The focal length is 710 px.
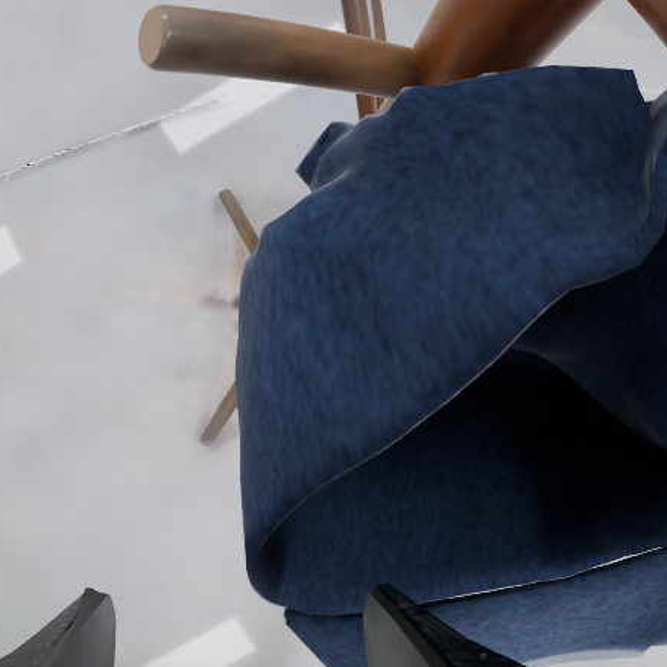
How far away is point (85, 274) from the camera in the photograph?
3.579 feet

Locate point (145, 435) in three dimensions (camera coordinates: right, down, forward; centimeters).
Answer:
(-29.7, 15.9, 108.5)

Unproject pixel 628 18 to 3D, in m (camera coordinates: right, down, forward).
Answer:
(0.590, -0.628, 1.242)

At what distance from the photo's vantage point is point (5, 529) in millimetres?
1046

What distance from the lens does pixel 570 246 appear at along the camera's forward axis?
83 mm

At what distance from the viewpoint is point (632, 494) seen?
0.211m

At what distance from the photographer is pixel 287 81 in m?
0.185

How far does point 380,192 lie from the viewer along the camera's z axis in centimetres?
11.6

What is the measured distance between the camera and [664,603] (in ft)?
0.647

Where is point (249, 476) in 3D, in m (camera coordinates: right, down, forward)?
(-0.016, 0.028, 0.135)

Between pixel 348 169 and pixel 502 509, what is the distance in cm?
12.9

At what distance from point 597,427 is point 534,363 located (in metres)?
0.036

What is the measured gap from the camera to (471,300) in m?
0.089

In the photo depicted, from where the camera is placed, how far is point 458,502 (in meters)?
0.212
